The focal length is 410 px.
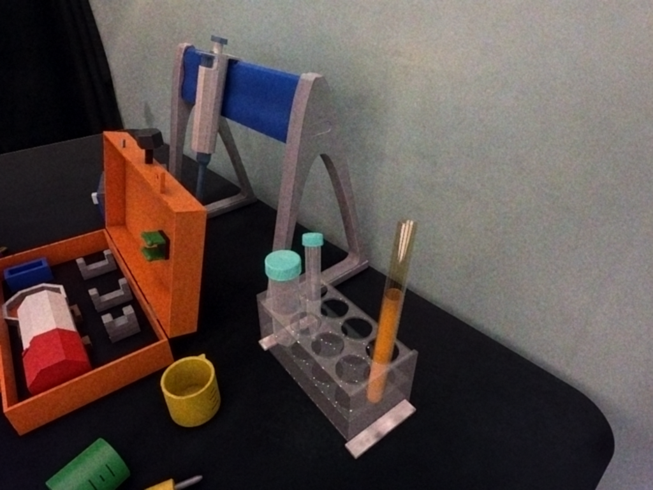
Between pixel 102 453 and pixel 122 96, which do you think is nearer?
pixel 102 453

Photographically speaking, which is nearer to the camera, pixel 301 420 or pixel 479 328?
pixel 301 420

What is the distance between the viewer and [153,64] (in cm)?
92.0

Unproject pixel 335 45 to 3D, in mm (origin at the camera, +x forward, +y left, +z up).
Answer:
(509, -11, 247)

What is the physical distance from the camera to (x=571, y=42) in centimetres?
32.9

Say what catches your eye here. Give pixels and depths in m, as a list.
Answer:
- canister (44, 309): 0.440 m
- yellow beaker (186, 387): 0.419 m
- clear test tube rack (384, 402): 0.367 m

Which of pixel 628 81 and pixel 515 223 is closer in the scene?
pixel 628 81

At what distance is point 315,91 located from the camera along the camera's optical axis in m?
0.40

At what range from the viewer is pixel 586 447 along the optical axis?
1.227 feet

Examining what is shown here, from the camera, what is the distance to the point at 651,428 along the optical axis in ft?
1.32

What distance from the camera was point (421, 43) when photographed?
1.392 ft

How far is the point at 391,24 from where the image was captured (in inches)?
17.35

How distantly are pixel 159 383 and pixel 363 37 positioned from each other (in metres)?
0.44

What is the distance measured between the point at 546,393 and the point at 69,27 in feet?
4.31

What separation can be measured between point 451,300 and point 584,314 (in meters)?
0.15

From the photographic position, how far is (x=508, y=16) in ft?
1.16

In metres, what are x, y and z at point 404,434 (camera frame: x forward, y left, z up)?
(0.384, -0.073, -0.176)

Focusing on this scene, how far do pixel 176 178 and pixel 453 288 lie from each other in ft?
1.45
